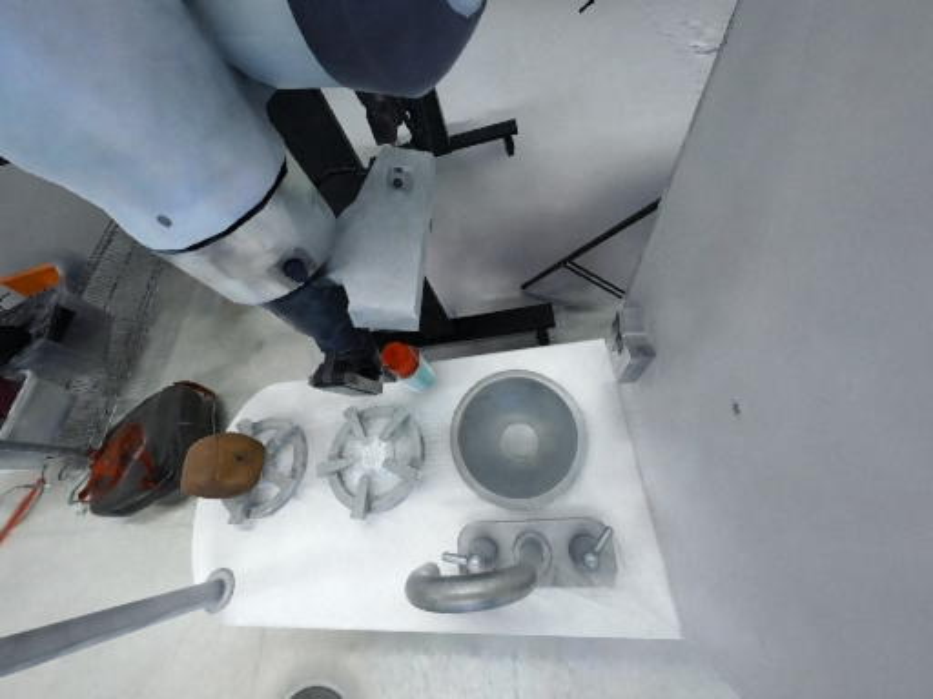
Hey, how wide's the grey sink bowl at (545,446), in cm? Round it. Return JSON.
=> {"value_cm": 16}
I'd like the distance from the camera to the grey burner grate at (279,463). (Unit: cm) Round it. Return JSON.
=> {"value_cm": 43}
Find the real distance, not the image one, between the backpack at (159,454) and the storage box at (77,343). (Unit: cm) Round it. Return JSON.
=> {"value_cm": 54}
